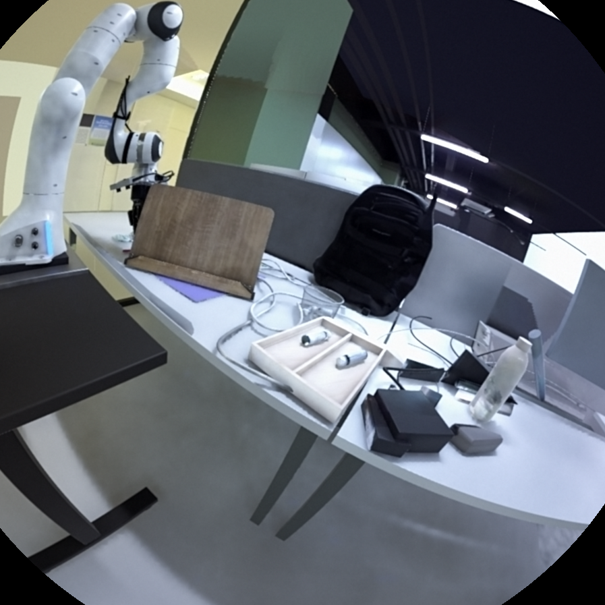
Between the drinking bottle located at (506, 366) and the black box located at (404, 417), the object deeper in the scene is the drinking bottle.
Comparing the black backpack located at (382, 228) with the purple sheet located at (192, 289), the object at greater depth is the black backpack.
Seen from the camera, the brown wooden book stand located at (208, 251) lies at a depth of 68.4 centimeters.
